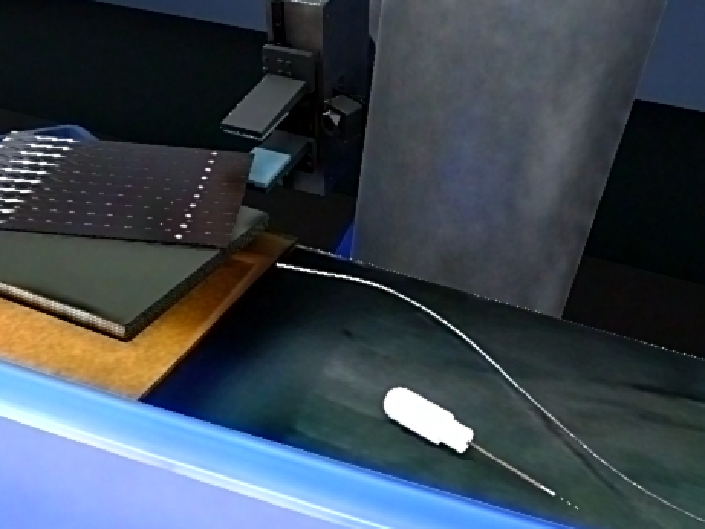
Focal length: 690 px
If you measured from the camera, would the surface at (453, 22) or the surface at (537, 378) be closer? Closer: the surface at (537, 378)
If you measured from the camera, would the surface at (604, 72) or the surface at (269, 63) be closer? Closer: the surface at (604, 72)
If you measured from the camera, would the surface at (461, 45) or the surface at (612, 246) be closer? Closer: the surface at (461, 45)
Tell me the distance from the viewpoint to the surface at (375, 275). About 36.9 cm.
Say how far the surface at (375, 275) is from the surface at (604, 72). I get 15.7 cm.
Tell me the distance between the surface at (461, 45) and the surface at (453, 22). I get 1.2 cm.
